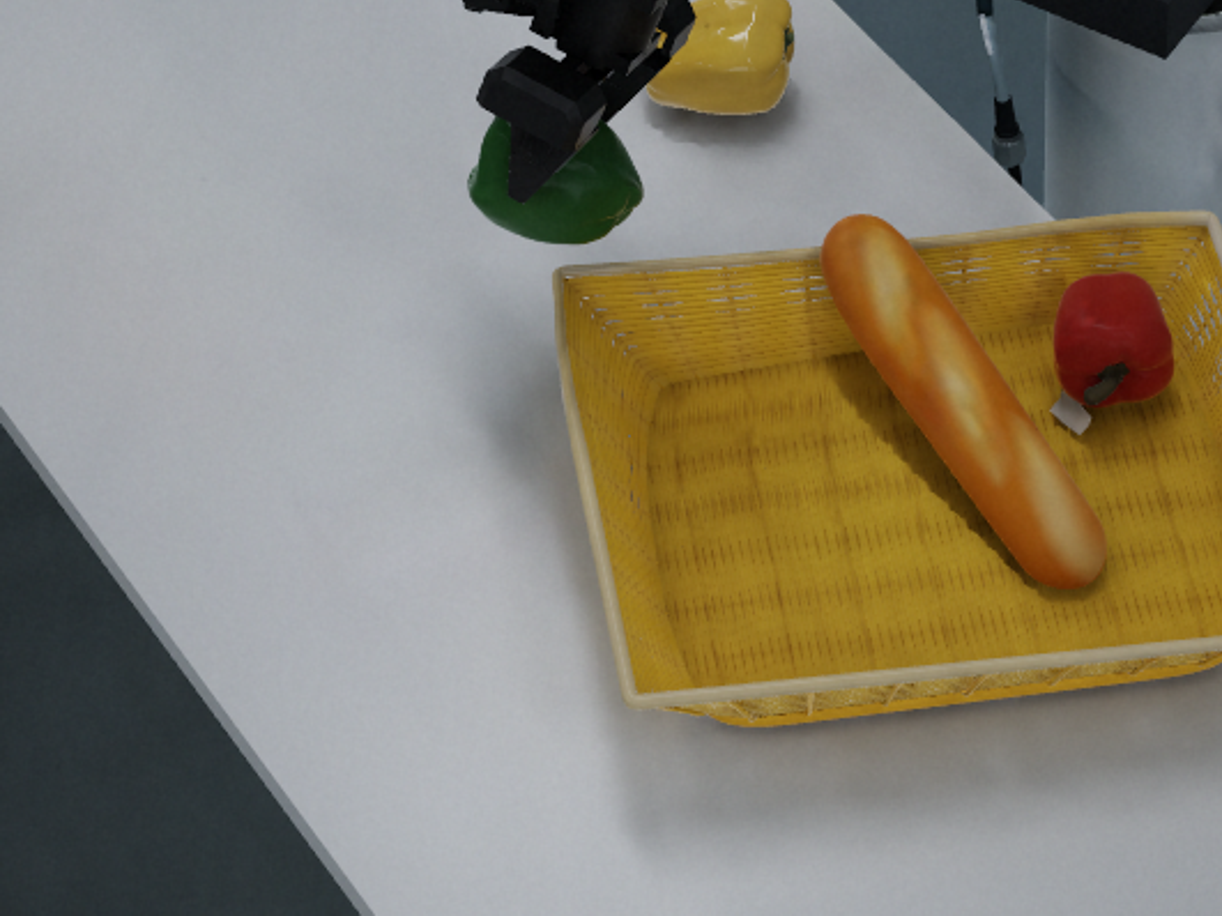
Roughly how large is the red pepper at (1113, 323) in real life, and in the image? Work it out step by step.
Physical size ≈ 7.5 cm
Edges: (1113, 274), (1113, 404)
Size in pixels = 404 − 274 = 130 px
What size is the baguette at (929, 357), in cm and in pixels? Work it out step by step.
Physical size ≈ 25.9 cm
Edges: (837, 223), (1085, 586)
Size in pixels = √((1085 − 837)² + (586 − 223)²) = 440 px
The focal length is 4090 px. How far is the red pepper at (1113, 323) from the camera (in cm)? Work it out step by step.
Distance = focal length × physical size ÷ size in pixels = 4090 × 7.5 ÷ 130 = 236.0 cm
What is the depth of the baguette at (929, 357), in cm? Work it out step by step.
Distance = focal length × physical size ÷ size in pixels = 4090 × 25.9 ÷ 440 = 240.8 cm
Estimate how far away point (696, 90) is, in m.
2.539
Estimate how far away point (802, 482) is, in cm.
236.0
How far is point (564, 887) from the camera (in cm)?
219.5
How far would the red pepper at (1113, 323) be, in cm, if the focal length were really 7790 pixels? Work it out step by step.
Distance = focal length × physical size ÷ size in pixels = 7790 × 7.5 ÷ 130 = 449.4 cm
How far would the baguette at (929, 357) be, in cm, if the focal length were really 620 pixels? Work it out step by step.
Distance = focal length × physical size ÷ size in pixels = 620 × 25.9 ÷ 440 = 36.5 cm
